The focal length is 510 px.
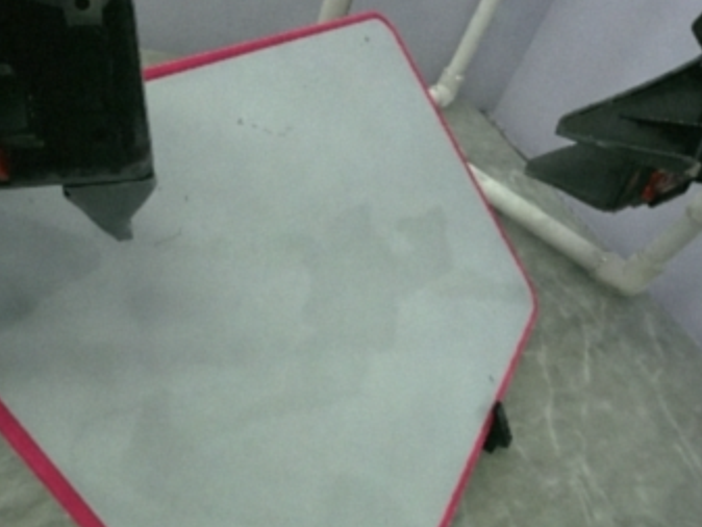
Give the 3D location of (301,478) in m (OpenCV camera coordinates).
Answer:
(-0.025, 0.103, 0.231)

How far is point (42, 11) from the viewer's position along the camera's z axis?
0.380 feet

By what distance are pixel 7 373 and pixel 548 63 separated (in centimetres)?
88.8

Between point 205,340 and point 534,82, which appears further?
point 534,82

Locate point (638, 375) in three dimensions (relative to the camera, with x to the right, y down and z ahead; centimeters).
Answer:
(27.5, 11.5, 52.4)

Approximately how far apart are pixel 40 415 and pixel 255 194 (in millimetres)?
154

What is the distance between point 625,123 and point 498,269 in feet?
0.483

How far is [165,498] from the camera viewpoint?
0.180 meters

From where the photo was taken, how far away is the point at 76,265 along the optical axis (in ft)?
0.614

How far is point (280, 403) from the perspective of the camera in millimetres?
237

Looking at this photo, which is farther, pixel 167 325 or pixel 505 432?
pixel 505 432

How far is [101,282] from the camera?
7.57 inches

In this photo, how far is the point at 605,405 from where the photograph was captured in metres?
0.475

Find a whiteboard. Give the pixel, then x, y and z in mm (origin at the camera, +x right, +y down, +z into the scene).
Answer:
(263, 482), at (-40, 99, 215)

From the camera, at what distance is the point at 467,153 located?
0.776 m

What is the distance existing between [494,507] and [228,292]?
0.252m

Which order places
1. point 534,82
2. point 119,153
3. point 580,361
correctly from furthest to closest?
point 534,82, point 580,361, point 119,153

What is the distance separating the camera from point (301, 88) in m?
0.336
